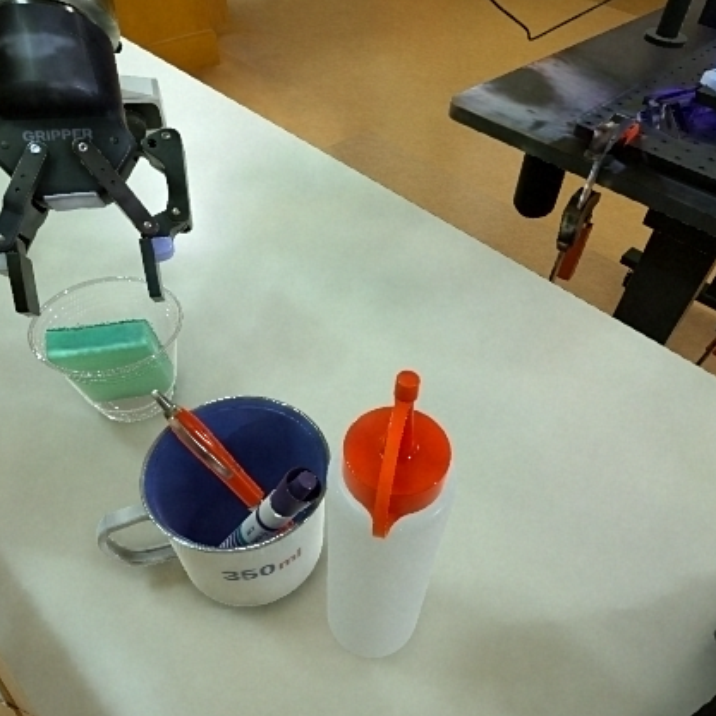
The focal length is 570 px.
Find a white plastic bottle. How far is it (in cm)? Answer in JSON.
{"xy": [378, 618], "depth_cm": 27.9}
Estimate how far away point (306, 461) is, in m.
0.35
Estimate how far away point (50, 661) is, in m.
0.31
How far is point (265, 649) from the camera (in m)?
0.33
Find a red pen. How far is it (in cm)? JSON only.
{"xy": [205, 440], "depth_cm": 31.0}
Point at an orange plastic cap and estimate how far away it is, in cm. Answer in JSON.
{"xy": [404, 471], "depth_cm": 20.9}
